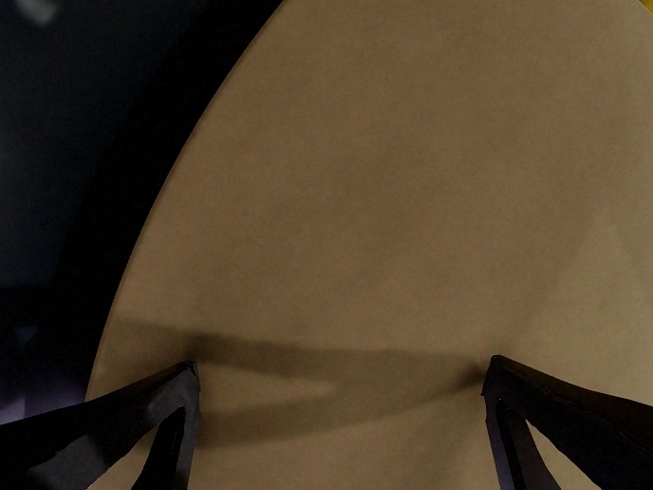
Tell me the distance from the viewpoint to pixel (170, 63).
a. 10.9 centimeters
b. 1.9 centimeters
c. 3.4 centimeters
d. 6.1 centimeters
a
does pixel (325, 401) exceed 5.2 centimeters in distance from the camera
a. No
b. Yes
b
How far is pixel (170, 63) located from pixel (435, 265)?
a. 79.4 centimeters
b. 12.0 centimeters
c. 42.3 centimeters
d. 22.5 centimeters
b
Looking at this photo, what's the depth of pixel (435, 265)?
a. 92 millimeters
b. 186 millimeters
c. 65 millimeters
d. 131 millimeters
a
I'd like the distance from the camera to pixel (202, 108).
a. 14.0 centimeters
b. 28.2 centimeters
a
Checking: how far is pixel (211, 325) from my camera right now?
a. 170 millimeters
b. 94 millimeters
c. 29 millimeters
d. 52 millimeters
b
